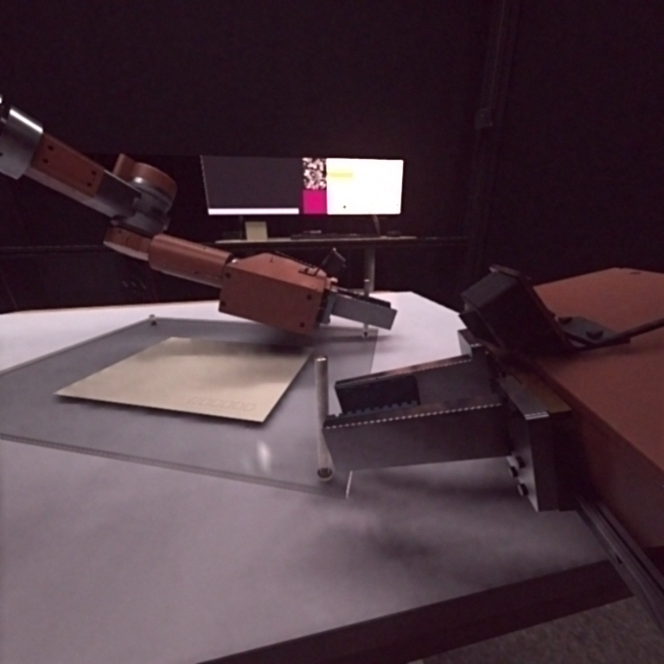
measured depth of the spot at <628, 439>: 0.066 m
viewer distance to the spot at <302, 326>: 0.264 m
depth order the spot at <480, 97> vs the spot at <393, 559> - farther: The spot at <480, 97>
larger camera distance the spot at <81, 491> or the spot at <506, 609>: The spot at <81, 491>
